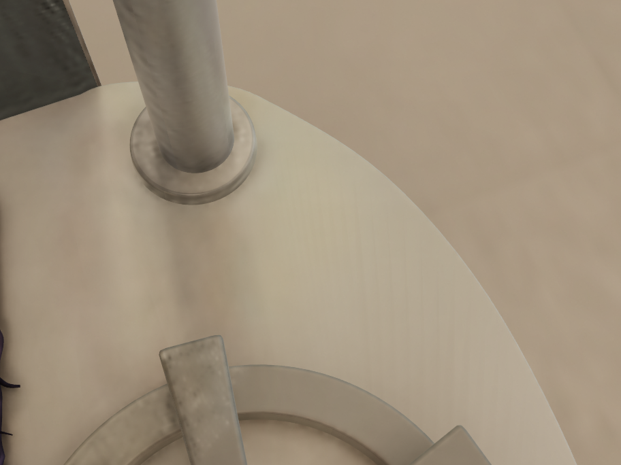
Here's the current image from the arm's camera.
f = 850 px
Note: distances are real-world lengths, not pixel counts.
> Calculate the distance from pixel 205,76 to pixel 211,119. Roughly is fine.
1 inch.
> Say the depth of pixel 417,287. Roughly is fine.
10 inches.
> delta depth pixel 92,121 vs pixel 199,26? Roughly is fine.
3 inches.
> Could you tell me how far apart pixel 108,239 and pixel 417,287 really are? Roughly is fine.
4 inches.
